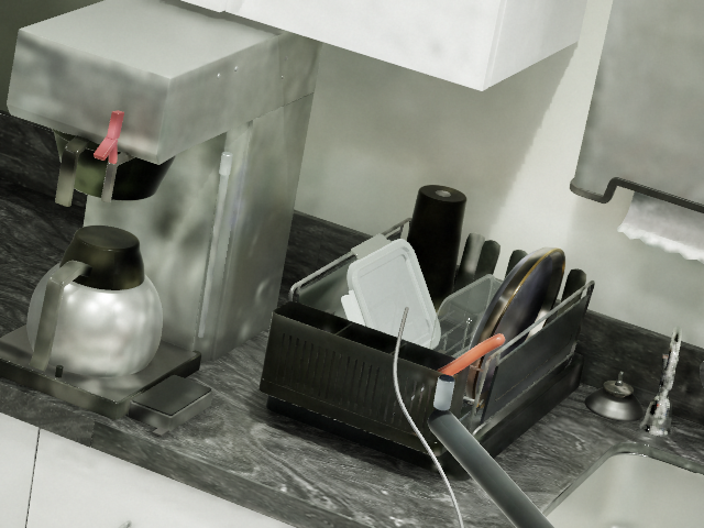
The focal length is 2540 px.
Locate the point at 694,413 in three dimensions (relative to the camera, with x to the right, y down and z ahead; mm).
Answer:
(464, 202, 3433)

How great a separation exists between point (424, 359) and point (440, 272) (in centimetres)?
34.2

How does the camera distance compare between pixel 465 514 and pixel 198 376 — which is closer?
pixel 465 514

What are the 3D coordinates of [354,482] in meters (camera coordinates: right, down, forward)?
(0.003, 0.266, 3.094)

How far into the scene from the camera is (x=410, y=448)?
315.8 cm

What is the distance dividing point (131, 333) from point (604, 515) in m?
0.689

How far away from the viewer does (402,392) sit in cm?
308.5

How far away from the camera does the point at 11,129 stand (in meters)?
3.804

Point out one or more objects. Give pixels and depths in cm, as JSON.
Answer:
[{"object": "coffee jug", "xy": [122, 333], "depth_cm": 316.6}, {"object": "orange handled utensil", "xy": [450, 369], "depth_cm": 308.2}, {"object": "sink strainer", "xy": [620, 393], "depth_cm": 340.3}, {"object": "black dish rack", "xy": [557, 371], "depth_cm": 348.6}]

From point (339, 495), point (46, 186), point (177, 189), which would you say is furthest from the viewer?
point (46, 186)

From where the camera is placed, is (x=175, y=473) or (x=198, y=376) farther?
(x=198, y=376)

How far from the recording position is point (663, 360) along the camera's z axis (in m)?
3.402

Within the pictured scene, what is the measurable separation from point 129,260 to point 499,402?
0.499 m

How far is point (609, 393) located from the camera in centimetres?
341.9

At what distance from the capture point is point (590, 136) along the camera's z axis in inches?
126.21

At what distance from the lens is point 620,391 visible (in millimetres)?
3407

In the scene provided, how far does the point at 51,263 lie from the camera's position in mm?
3566

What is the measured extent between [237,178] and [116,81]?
297 mm
